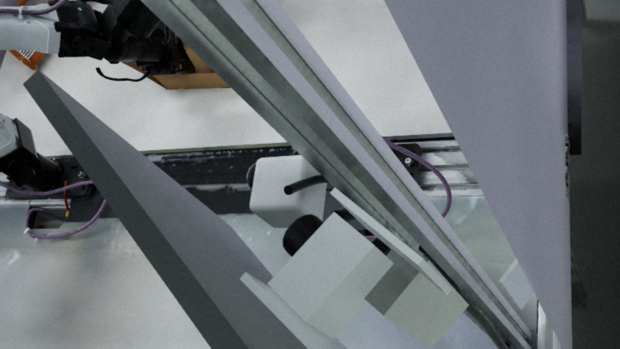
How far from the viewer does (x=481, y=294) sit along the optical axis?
0.666m

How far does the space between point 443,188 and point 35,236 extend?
74.0cm

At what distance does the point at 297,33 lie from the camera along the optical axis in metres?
0.332

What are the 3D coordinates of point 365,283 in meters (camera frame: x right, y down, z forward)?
(0.028, 0.055, 0.372)

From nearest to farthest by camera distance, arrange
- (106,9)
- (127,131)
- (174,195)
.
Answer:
(174,195) → (106,9) → (127,131)

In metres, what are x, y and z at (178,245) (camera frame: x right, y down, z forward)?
(-0.056, 0.030, 0.309)

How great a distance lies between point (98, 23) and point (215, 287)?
0.944m

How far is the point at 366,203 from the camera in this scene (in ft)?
1.508

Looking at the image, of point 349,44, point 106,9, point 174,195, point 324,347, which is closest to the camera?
point 324,347

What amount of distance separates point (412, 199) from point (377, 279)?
0.135 metres

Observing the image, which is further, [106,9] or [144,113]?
[144,113]

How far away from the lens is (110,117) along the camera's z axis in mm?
1388

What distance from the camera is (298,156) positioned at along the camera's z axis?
0.417 meters

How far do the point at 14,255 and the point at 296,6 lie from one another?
689 millimetres

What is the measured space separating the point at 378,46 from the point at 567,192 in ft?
1.304

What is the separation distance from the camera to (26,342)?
125.8 cm

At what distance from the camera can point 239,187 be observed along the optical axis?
1198 mm

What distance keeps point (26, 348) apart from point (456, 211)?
2.520 feet

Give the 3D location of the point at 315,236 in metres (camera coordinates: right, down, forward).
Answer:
(0.003, 0.031, 0.371)

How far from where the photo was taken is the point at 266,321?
342 mm

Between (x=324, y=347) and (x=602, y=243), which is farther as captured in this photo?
(x=602, y=243)

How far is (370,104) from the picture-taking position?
1161mm

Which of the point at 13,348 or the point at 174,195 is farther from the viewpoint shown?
the point at 13,348
